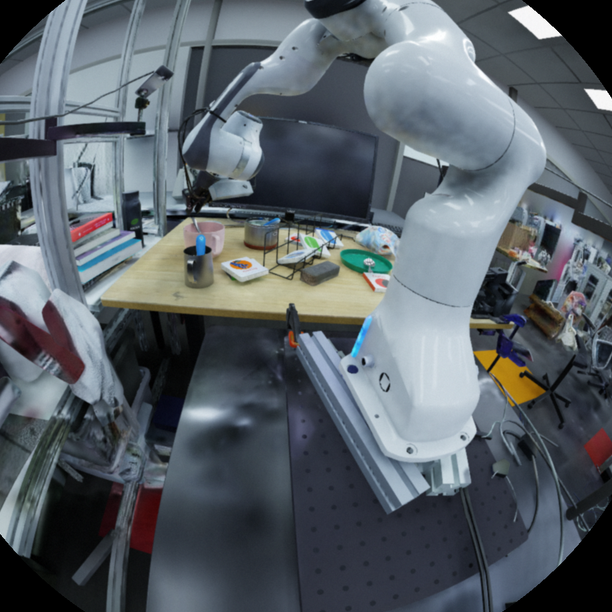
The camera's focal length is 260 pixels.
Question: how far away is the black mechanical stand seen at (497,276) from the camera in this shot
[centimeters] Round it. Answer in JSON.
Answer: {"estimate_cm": 63}

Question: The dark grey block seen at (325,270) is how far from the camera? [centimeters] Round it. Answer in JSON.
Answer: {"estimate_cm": 69}

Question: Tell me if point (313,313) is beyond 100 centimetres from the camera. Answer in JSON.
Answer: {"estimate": false}

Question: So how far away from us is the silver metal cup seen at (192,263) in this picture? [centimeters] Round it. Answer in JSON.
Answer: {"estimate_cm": 52}

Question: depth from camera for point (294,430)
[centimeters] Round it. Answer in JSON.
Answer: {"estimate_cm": 31}

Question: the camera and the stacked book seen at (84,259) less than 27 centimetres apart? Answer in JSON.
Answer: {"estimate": false}

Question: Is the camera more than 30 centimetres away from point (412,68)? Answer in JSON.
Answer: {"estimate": false}

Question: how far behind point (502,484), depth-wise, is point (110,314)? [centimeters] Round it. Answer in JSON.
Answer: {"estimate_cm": 127}

